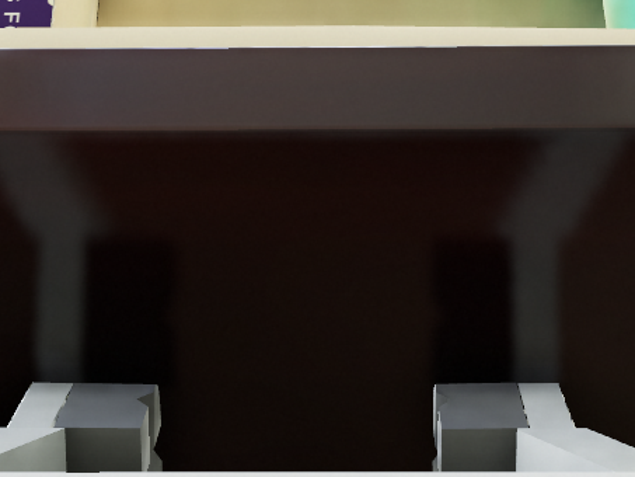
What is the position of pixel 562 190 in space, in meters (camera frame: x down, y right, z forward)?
(-0.005, 0.025, 0.169)

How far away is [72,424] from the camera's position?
181 mm

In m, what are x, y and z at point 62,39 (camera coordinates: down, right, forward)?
(-0.022, -0.028, 0.182)

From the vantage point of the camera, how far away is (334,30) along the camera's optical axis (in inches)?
7.16

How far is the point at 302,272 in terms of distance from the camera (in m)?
0.181

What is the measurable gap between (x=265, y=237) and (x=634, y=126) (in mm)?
41

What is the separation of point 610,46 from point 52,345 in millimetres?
72

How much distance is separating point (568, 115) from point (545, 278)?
24 millimetres

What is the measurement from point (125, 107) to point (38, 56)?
12 mm

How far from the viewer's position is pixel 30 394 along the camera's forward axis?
0.189 meters

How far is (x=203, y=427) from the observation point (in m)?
0.204

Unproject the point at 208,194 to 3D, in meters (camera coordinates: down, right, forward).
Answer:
(-0.005, -0.011, 0.171)

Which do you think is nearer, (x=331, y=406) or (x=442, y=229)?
(x=442, y=229)

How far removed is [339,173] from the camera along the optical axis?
0.551 ft

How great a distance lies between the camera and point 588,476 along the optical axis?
144 millimetres

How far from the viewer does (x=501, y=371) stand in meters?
0.194

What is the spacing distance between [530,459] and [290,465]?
43 millimetres

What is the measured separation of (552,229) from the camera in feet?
0.571
